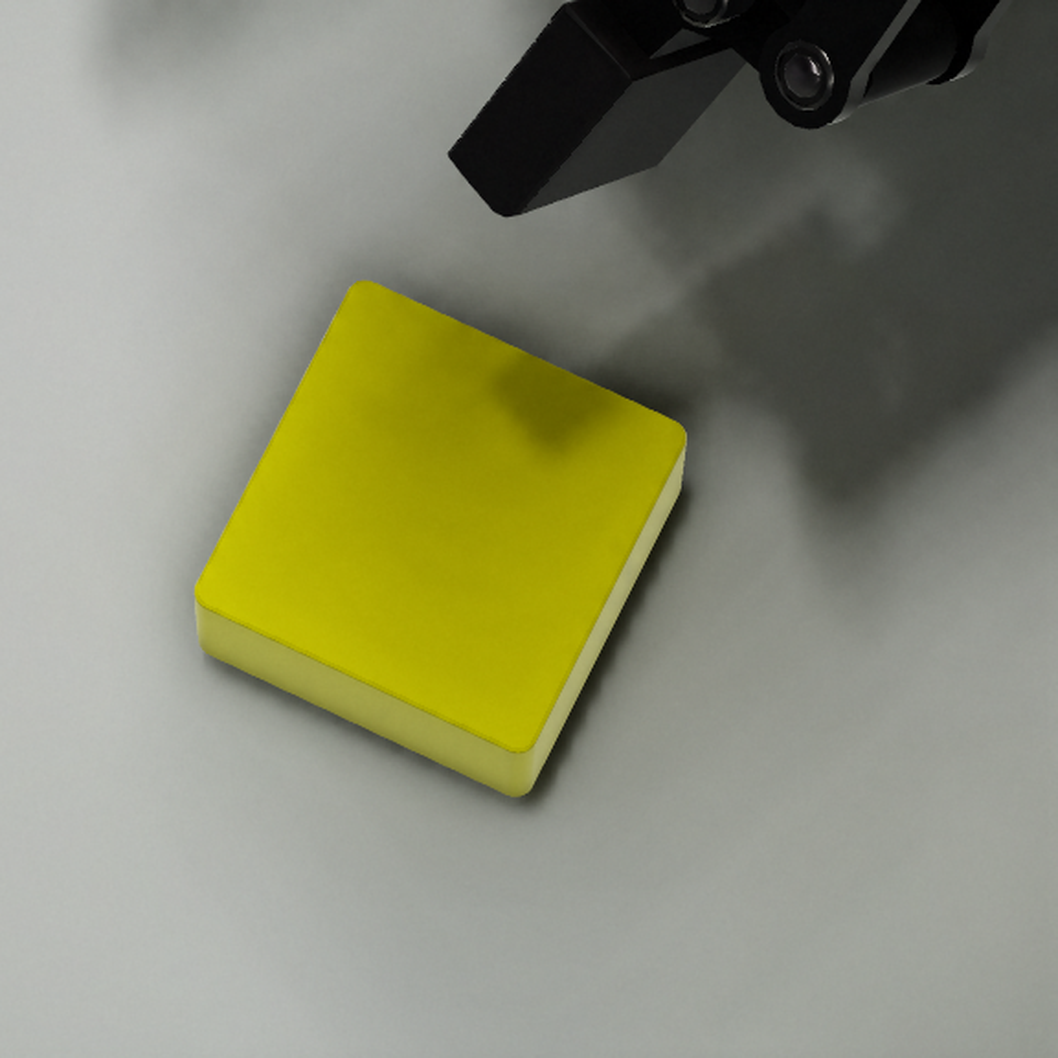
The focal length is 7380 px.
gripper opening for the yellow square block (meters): 0.031
